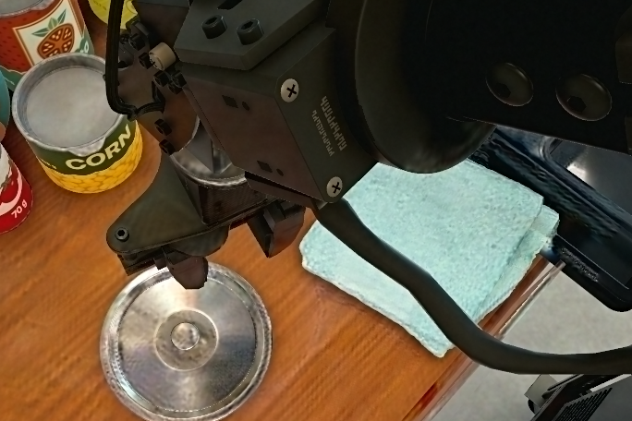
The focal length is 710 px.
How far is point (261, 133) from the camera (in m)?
0.131
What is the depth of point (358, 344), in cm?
41.1
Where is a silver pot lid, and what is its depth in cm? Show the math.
Pixel: (188, 334)
Endpoints: (99, 353), (272, 338)
Size in the image = √((272 − 99)² + (353 − 338)²) = 174 px
Physical size ≈ 9.9 cm
Distance from the camera = focal length × physical size ÷ size in the image = 710 × 9.9 ÷ 174 = 40.4 cm
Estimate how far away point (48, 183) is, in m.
0.448
